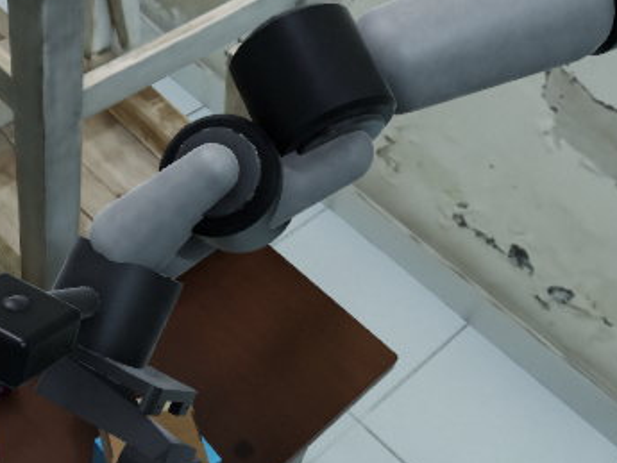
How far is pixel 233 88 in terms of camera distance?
1.110 meters

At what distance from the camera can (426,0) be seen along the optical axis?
479mm

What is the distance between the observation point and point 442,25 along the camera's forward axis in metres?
0.473

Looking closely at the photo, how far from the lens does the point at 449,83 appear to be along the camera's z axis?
482 mm

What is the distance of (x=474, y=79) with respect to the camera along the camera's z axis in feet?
1.601

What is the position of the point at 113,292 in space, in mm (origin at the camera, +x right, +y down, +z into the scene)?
(-89, 28, 452)

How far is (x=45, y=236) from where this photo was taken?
882 mm

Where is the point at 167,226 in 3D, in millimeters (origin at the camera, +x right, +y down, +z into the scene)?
(-63, -2, 446)

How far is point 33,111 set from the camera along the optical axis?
0.748 meters

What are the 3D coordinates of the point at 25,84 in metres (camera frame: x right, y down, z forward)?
(-0.209, -0.109, 0.730)

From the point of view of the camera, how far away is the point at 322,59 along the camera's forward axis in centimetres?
45.1

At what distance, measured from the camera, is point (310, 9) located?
458 millimetres
